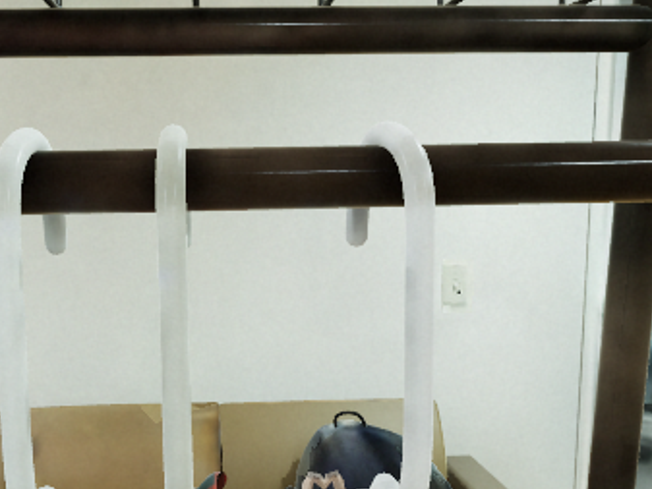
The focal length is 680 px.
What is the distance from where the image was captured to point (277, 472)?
1.733 metres

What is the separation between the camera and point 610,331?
1.063ft

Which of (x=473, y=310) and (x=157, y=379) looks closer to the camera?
(x=157, y=379)

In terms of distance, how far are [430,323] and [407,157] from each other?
3.9 cm

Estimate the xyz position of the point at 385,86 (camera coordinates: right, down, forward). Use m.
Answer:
(0.152, -0.431, 1.944)

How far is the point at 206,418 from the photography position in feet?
5.808

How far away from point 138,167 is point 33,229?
1.777 meters

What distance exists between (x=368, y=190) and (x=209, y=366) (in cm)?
180.0

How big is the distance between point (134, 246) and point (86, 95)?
16.78 inches

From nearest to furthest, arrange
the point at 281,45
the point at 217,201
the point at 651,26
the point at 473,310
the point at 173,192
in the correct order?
1. the point at 173,192
2. the point at 217,201
3. the point at 281,45
4. the point at 651,26
5. the point at 473,310

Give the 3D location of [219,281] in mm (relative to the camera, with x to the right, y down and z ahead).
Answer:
(-302, 103, 1894)

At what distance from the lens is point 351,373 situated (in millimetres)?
1997

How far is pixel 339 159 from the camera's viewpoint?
0.177 meters

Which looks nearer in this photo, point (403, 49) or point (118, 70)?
point (403, 49)

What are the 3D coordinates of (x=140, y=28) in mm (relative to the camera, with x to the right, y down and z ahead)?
(-72, -83, 259)

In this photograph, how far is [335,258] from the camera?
6.421 ft

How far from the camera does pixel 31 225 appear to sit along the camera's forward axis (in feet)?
5.817

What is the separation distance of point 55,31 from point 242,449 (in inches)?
63.55

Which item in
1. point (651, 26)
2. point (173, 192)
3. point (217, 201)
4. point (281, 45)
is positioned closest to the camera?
point (173, 192)

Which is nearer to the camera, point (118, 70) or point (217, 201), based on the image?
point (217, 201)

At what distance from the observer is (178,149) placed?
15.5 centimetres

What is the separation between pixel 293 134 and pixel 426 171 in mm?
1767

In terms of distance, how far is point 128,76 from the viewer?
1796 mm
